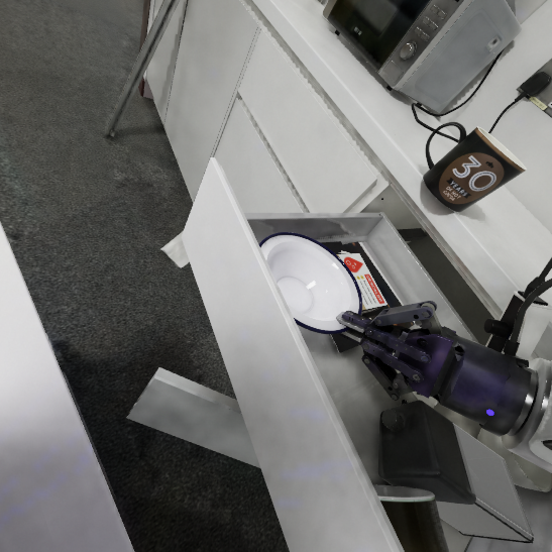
### Let me check the distance from the black mug @ (473, 176) to the point at (348, 361). No need to be exact.
approx. 0.33m

### For the black mug @ (473, 176) and the cabinet door @ (207, 32), whose distance to the camera is larger?
the cabinet door

### For this image, is the grey microwave @ (453, 6) less than 0.3m away from the camera?
nope

